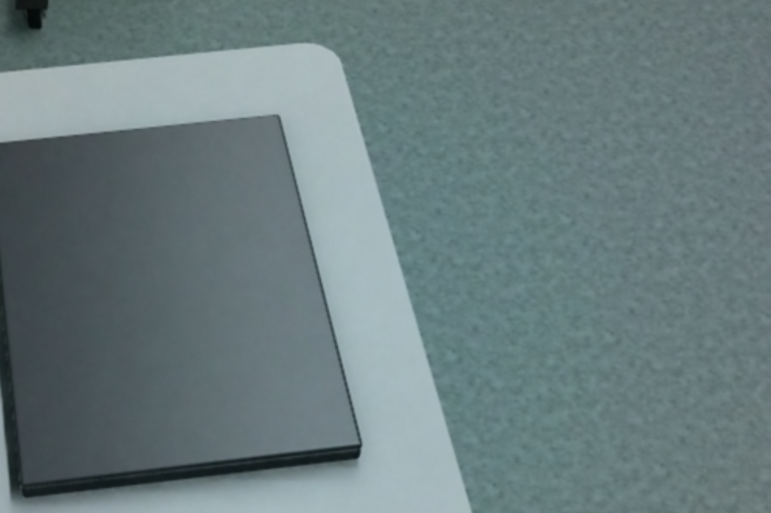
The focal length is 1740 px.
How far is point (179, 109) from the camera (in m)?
1.38
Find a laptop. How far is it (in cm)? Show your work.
Position in the image: (143, 304)
Edges: (3, 321), (322, 285)
Apparent size = sqrt((322 - 3)**2 + (321 - 285)**2) = 321 px
Physical size ~ 22.9 cm
Depth = focal length * physical size / apparent size = 1740 * 22.9 / 321 = 124.1 cm
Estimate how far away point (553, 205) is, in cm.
243.1
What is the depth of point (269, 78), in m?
1.41
